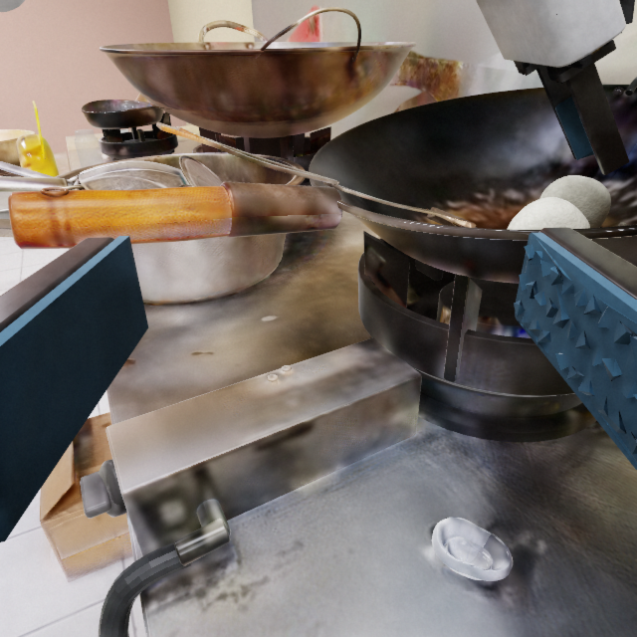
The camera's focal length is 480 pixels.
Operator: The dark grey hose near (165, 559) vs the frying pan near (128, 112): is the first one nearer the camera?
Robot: Yes
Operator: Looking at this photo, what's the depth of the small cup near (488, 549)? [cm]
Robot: About 32.0 centimeters
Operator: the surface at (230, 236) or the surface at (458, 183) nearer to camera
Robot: The surface at (230, 236)
